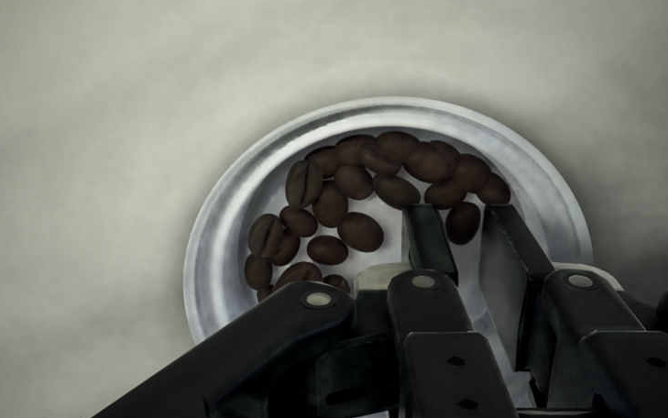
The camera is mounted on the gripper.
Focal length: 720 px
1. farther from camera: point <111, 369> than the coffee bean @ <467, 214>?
Yep
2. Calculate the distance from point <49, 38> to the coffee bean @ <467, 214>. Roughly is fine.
0.10 m
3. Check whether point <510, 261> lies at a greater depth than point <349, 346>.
Yep
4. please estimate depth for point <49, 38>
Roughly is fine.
0.16 m
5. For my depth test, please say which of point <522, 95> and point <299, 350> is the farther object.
Point <522, 95>
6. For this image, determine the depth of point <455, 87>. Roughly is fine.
0.17 m
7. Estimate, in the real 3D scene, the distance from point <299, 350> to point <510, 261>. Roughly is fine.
0.05 m
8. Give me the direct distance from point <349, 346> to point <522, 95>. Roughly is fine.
0.08 m
